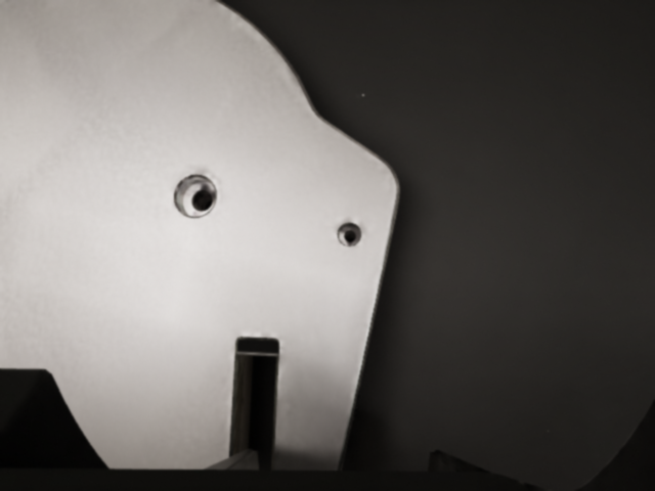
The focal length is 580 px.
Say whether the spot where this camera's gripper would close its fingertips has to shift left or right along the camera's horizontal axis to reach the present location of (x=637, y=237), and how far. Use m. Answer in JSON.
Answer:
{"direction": "right", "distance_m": 0.091}

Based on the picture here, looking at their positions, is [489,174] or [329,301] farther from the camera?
[489,174]

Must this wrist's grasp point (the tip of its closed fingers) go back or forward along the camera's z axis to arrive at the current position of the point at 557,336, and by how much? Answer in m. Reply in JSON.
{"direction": "forward", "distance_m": 0.022}

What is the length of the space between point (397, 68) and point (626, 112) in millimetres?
74

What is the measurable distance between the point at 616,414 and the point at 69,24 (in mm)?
205

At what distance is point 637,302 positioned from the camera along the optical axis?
0.580 ft

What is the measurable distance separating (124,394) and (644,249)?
0.160 m

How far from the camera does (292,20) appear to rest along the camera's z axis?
0.651 ft

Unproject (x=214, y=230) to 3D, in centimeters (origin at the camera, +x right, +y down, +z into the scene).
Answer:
(-3.3, -0.4, 17.0)

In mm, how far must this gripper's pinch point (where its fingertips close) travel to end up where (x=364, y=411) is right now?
26

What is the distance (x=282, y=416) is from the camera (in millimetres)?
161

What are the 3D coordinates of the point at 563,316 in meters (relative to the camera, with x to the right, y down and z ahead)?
(0.072, 0.022, 0.178)

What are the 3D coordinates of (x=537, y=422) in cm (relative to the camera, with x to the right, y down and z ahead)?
(6.3, 5.3, 17.5)

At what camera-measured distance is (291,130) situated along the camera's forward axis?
0.172m

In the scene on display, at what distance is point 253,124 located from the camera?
0.568 ft

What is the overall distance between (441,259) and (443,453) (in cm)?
6.1

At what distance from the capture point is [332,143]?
0.559 feet

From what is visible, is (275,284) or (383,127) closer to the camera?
(275,284)

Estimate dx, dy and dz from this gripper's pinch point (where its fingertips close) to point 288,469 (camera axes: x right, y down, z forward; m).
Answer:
(-0.015, 0.003, 0.004)

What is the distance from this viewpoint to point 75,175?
0.176m

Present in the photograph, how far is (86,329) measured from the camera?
170 mm

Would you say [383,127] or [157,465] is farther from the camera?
[383,127]

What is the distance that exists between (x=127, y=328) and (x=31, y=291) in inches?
1.25

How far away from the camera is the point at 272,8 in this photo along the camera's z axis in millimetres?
200

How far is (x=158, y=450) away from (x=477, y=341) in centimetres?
9.9
